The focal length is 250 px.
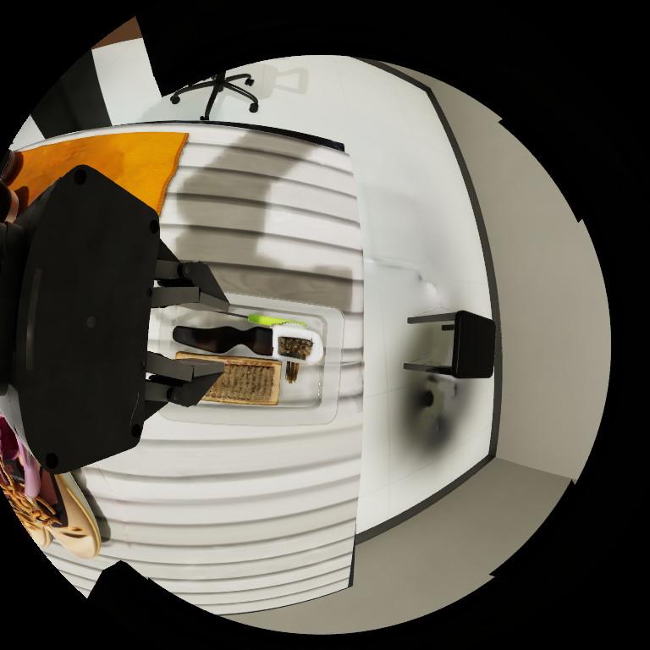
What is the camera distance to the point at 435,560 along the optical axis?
80.4 cm

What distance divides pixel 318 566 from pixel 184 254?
488 millimetres

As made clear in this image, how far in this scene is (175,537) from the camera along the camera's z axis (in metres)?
0.196

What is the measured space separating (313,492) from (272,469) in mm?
70

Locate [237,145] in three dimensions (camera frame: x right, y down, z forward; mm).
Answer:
(-116, -238, 257)

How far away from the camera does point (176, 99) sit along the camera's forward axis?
31.11 inches

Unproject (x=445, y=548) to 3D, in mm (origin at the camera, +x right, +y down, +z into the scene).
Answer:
(667, 1238, 868)

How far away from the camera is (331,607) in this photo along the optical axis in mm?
611

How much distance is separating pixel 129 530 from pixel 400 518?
1.618 meters

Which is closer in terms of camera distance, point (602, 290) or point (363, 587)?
point (363, 587)

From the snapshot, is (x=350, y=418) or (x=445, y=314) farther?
(x=445, y=314)

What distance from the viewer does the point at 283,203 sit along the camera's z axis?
0.280 meters

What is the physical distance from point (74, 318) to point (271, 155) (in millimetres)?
326

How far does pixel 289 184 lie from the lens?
11.20 inches

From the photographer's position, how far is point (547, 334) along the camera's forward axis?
50.27 inches

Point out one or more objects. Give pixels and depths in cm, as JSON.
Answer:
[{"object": "black office chair", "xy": [217, 79], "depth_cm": 76.8}, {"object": "dark handled shoe brush", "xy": [293, 344], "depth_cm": 25.0}]

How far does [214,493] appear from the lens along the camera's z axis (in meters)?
0.227

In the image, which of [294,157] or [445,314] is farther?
[445,314]
